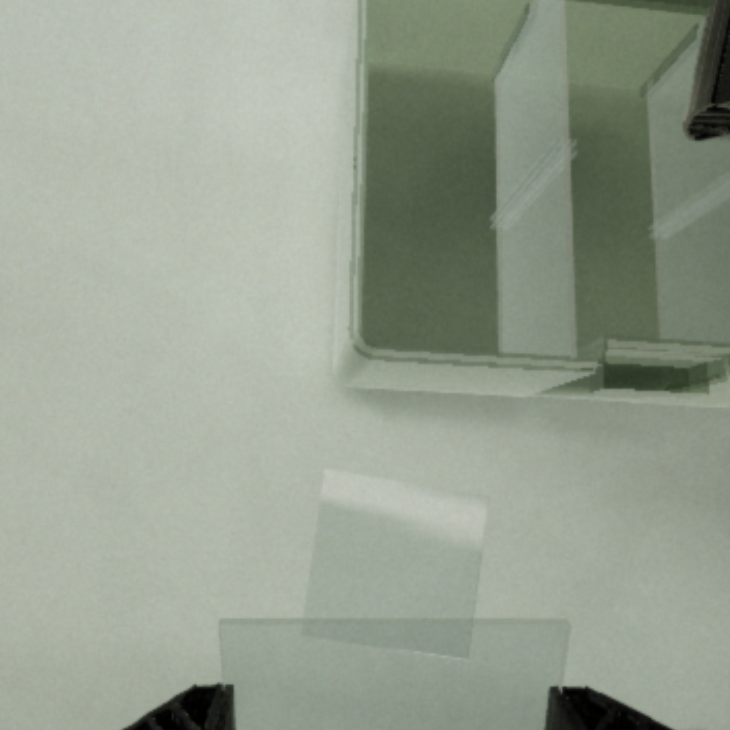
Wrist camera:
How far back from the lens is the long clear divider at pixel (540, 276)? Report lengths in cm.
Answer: Roughly 18 centimeters.
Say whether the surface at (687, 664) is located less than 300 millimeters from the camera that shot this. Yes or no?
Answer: Yes.
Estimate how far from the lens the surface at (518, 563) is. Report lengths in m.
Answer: Roughly 0.20 meters.
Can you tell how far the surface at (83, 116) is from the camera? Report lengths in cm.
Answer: Roughly 20 centimeters.
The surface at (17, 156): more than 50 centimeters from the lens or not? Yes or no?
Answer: No.
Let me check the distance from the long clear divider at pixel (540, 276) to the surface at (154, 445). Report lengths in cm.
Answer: Roughly 12 centimeters.
